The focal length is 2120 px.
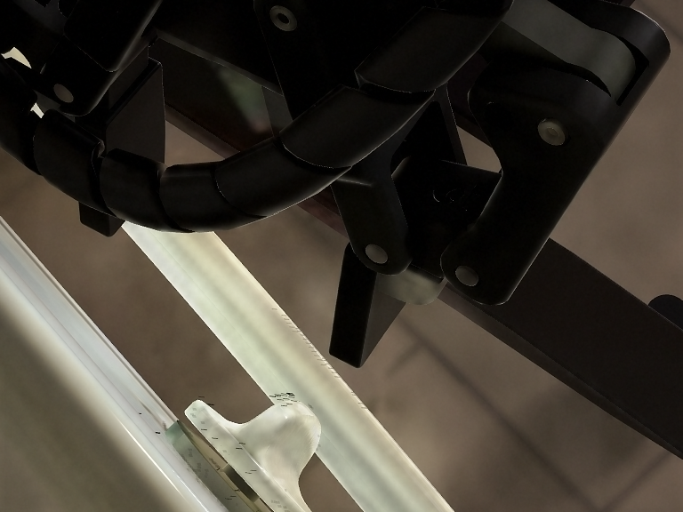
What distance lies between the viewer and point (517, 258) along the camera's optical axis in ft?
1.192

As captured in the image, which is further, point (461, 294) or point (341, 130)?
point (461, 294)

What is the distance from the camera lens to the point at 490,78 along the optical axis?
0.338 m

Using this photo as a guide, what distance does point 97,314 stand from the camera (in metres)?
1.533

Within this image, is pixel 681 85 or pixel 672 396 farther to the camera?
pixel 681 85

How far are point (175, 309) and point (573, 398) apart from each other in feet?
0.958

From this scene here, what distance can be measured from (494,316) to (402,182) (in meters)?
0.977

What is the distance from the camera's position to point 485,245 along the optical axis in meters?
0.365

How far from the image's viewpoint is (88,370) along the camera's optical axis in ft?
1.731

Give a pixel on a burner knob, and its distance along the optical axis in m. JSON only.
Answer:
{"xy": [252, 458], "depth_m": 0.558}

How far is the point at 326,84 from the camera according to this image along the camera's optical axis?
351mm

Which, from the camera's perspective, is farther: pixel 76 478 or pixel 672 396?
pixel 672 396

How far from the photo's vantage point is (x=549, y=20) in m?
0.341

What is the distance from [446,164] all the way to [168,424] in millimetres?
239

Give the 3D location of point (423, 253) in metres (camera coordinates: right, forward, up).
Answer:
(0.015, 0.386, 0.000)

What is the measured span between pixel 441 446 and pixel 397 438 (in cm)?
3.1

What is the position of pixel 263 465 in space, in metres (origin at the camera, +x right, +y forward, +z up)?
(-0.020, 0.558, -0.055)

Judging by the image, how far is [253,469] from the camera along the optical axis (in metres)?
0.557
